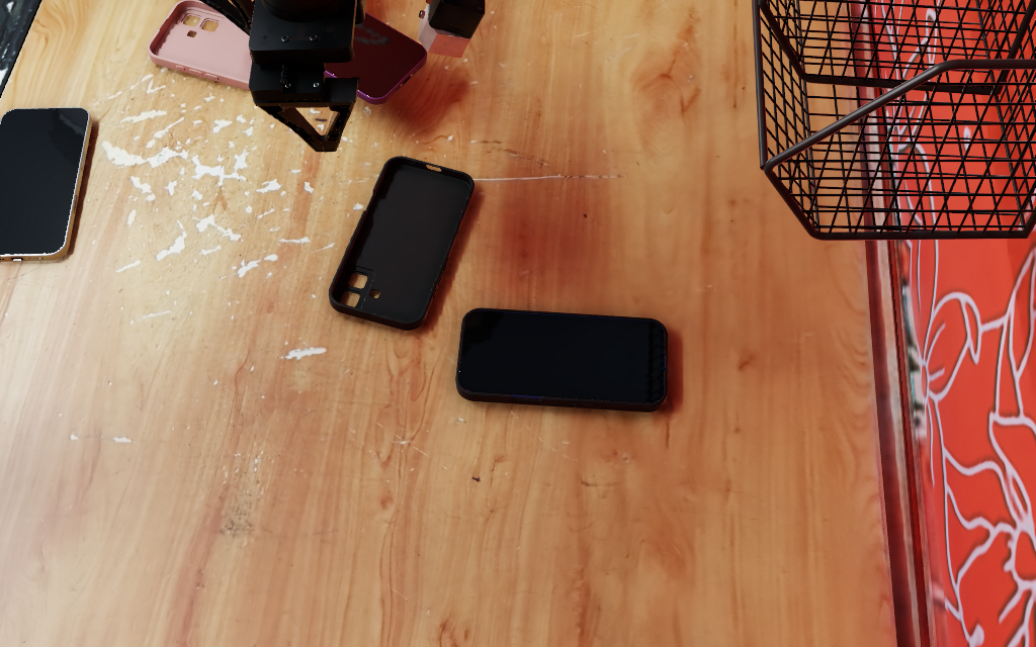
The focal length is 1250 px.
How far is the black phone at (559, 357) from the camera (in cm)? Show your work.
Actual span ~ 14.6 cm
Edges: (462, 352), (665, 364)
Apparent span = sqrt((665 - 462)**2 + (364 - 352)**2) = 203 px
Depth = focal length * actual span / apparent span = 1250 * 14.6 / 203 = 89.9 cm
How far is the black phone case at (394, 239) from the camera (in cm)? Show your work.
Actual span ~ 7.7 cm
Edges: (357, 225), (449, 260)
Apparent span = sqrt((449 - 357)**2 + (260 - 225)**2) = 98 px
Depth = focal length * actual span / apparent span = 1250 * 7.7 / 98 = 98.2 cm
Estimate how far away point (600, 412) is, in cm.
88.3
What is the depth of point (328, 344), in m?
0.910
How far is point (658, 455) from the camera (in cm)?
86.5
